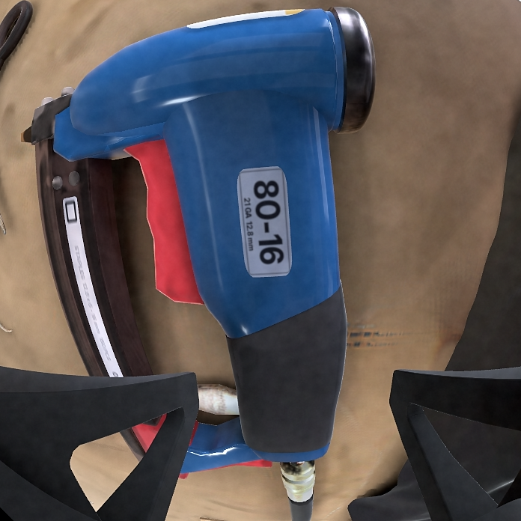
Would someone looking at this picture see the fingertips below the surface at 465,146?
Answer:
yes
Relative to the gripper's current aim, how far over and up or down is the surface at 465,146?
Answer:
7.7 cm right, then 9.3 cm up
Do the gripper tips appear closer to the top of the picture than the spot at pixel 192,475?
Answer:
yes
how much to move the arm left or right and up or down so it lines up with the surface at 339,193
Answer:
1.7 cm right, then 6.9 cm up
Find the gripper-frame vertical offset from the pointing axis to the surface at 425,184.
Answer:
7.4 cm up
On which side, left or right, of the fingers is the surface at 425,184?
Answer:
right
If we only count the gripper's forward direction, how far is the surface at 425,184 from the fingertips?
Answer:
1.9 cm
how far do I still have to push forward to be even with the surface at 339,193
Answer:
2.0 cm
